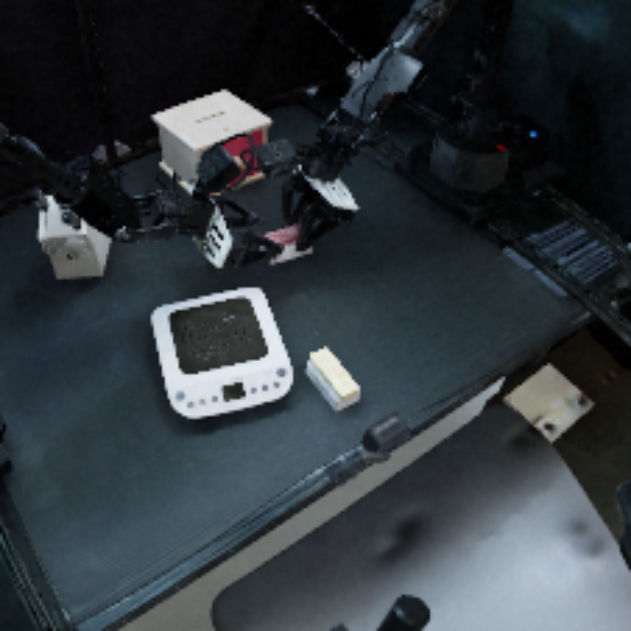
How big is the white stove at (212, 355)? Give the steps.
Actual size ≈ 15.4 cm
Edge pixels: (162, 366), (281, 340)
Size in the image = sqrt((281 - 162)^2 + (366 - 340)^2) = 122 px
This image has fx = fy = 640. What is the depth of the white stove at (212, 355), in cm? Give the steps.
Depth = focal length * actual size / size in the image = 640 * 15.4 / 122 = 80.8 cm
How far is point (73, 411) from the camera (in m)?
0.78
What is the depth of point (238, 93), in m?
1.18
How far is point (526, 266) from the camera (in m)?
0.95
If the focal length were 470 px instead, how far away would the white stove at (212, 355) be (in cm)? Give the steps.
Depth = focal length * actual size / size in the image = 470 * 15.4 / 122 = 59.3 cm
